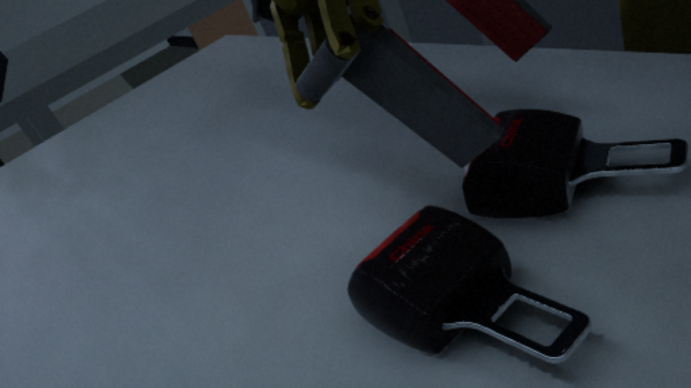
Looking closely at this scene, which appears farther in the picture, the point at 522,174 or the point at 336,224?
the point at 336,224

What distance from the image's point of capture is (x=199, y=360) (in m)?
0.265

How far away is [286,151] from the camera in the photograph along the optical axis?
411mm

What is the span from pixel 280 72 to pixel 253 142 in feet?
0.450

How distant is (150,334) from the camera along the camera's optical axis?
0.295m

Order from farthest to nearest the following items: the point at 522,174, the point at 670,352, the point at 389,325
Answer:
the point at 522,174 → the point at 389,325 → the point at 670,352

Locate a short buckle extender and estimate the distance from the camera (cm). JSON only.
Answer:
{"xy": [429, 294], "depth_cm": 21.0}

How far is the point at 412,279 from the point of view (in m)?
0.215

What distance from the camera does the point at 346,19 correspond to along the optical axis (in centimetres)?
20.0

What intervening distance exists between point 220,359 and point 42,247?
9.38 inches

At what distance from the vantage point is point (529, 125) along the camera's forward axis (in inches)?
10.50

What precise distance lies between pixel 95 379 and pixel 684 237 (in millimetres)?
261

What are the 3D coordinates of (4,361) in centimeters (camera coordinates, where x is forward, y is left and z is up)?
(32.4, 18.5, -9.1)

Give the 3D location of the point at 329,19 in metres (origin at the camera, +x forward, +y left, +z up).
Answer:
(0.195, 0.005, 0.057)

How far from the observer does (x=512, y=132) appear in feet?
0.872

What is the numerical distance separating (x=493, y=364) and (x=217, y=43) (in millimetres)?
629

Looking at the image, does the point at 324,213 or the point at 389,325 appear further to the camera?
the point at 324,213

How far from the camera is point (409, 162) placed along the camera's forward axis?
33.9 centimetres
